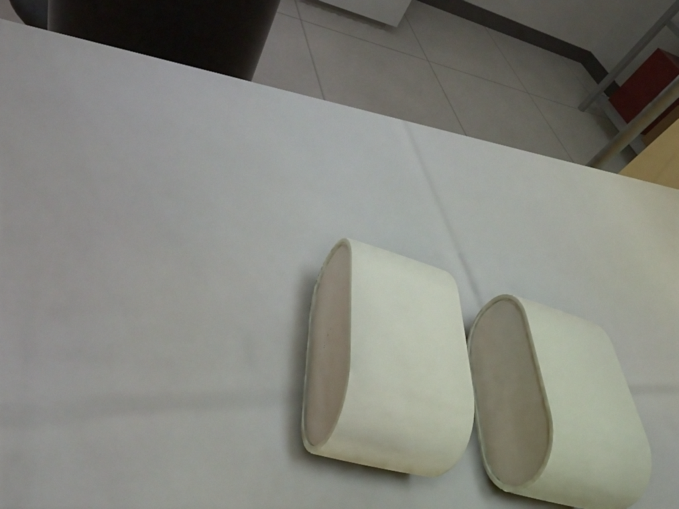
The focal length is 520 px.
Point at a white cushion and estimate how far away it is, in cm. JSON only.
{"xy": [382, 378], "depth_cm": 14.6}
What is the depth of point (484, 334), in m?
0.214
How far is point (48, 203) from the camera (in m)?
0.180
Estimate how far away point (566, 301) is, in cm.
27.6
